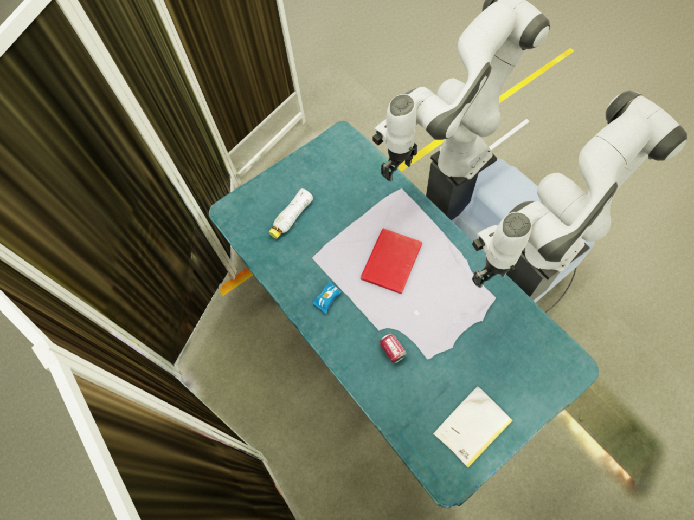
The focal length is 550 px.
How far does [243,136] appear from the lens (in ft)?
9.350

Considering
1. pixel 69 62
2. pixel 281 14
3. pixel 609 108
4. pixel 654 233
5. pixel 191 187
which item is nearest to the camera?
pixel 69 62

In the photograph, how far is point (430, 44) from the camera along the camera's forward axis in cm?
342.6

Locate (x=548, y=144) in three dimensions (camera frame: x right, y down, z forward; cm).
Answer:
(112.6, -64.4, 306.7)

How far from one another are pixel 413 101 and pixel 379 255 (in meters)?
0.657

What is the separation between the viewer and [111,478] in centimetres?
78.2

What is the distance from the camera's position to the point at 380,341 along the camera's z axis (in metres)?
1.888

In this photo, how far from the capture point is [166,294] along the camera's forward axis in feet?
7.384

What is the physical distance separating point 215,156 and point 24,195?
1.317 meters

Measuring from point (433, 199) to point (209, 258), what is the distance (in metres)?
1.040

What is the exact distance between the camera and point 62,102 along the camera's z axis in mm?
1402

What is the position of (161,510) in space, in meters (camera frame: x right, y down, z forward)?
(-0.307, 0.416, 0.911)

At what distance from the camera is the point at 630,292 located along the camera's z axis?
268.2cm

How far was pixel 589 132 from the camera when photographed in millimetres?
3087

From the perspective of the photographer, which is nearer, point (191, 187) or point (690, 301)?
point (191, 187)

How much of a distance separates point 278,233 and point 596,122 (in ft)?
6.832

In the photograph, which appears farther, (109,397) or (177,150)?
(177,150)
